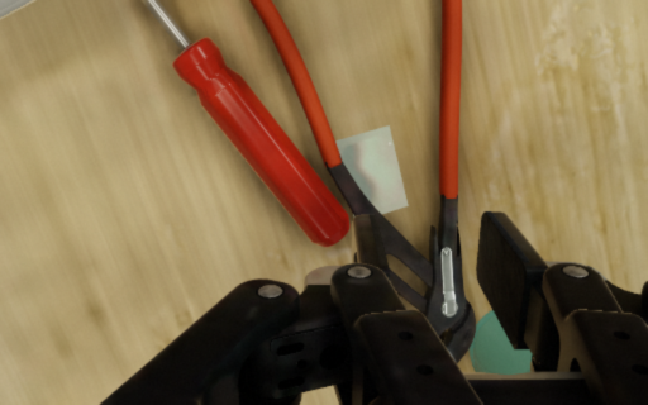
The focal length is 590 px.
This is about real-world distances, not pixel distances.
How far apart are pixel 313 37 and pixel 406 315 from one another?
23.6cm

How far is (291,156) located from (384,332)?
210 millimetres

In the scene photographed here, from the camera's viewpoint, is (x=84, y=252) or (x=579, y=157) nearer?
(x=84, y=252)

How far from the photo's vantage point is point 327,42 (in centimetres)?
31.1

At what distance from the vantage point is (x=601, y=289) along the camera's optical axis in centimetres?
11.6

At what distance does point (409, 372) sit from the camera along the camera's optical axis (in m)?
0.085

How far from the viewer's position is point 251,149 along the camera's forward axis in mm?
293

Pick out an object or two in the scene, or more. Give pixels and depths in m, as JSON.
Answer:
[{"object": "pliers", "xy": [444, 266], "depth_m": 0.336}]

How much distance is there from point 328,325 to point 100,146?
225mm

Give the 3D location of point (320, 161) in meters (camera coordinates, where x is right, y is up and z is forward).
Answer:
(-0.002, 0.023, 0.324)

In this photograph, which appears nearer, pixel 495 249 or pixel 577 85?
pixel 495 249

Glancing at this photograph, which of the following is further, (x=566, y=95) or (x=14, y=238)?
(x=566, y=95)

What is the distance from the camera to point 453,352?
0.351m

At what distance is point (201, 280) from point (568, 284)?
0.241 meters

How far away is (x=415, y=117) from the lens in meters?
0.328

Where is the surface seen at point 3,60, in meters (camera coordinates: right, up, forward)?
(-0.156, 0.069, 0.286)

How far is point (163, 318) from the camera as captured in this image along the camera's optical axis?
1.076ft

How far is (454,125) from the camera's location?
0.319 meters
